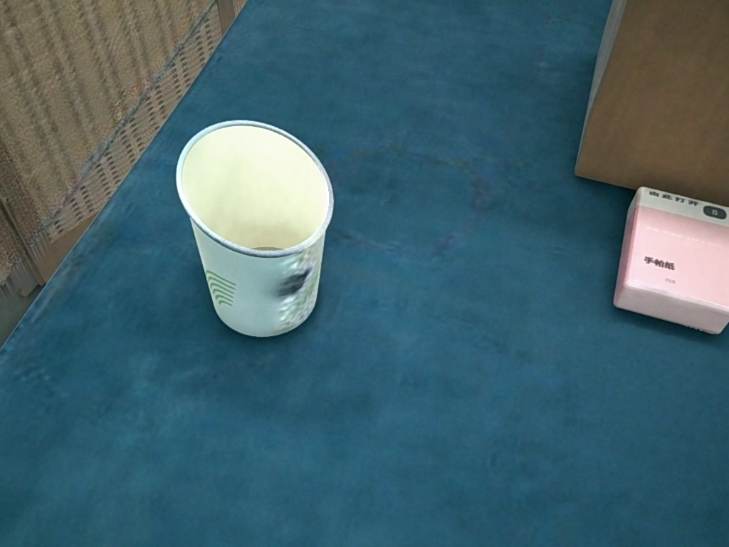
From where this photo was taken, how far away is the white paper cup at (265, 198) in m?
about 0.367 m

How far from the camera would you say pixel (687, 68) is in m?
about 0.366 m

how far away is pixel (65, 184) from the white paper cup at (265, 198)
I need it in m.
about 0.953 m

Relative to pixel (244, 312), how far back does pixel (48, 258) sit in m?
about 0.913 m

